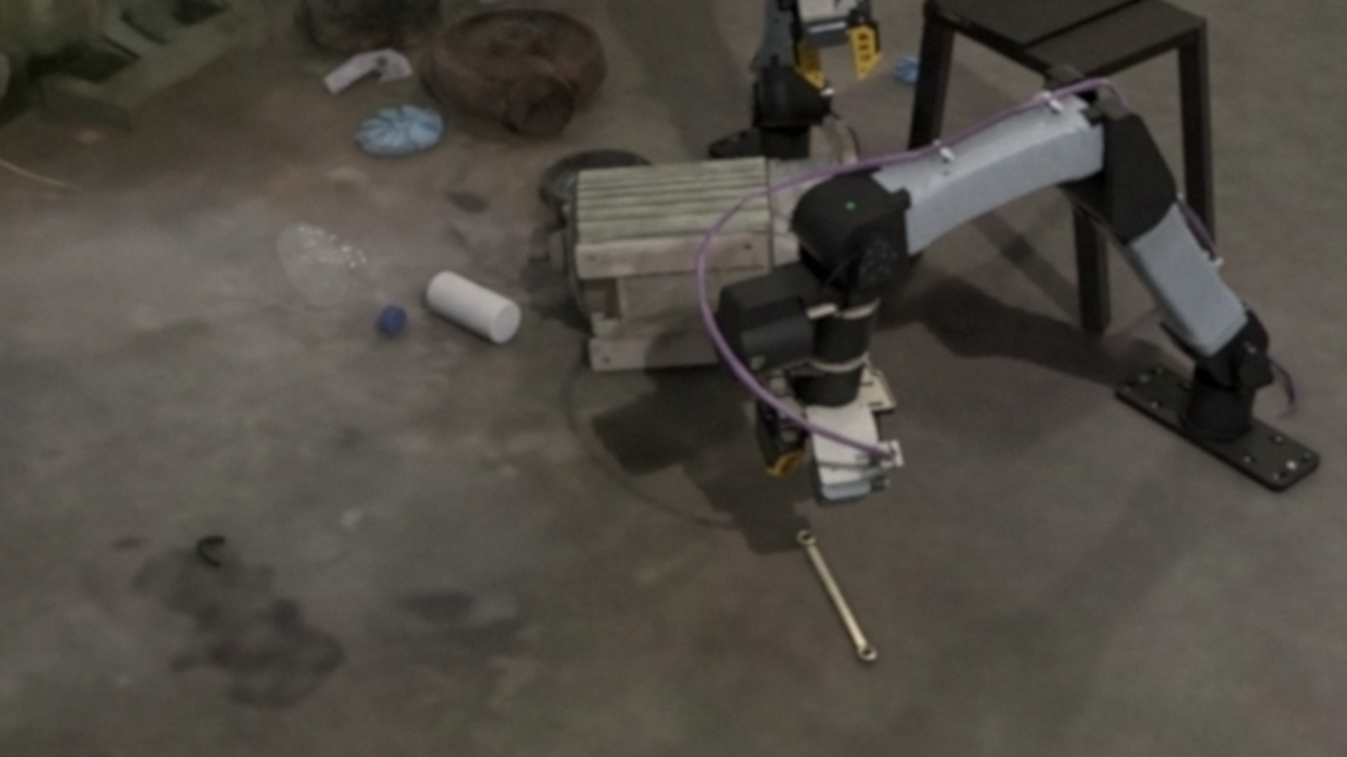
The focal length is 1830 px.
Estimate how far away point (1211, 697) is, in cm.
148.0
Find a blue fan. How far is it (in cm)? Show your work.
Pixel: (422, 127)
Endpoints: (362, 130), (442, 130)
Apparent size = 442 - 362 = 80 px
Real size: about 9.6 cm
Distance from the camera = focal length * real size / apparent size = 1830 * 9.6 / 80 = 219.6 cm
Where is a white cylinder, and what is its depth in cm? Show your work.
Pixel: (494, 324)
Endpoints: (428, 284), (516, 328)
Apparent size = sqrt((516 - 428)^2 + (328 - 284)^2) = 98 px
Real size: about 10.2 cm
Distance from the camera = focal length * real size / apparent size = 1830 * 10.2 / 98 = 190.5 cm
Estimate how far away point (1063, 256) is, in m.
1.993
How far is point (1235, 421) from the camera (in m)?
1.711
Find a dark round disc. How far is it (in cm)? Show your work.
Pixel: (348, 26)
Endpoints: (299, 14), (442, 2)
Apparent size = sqrt((442 - 299)^2 + (14 - 2)^2) = 144 px
Real size: about 18.2 cm
Distance from the camera = focal length * real size / apparent size = 1830 * 18.2 / 144 = 231.3 cm
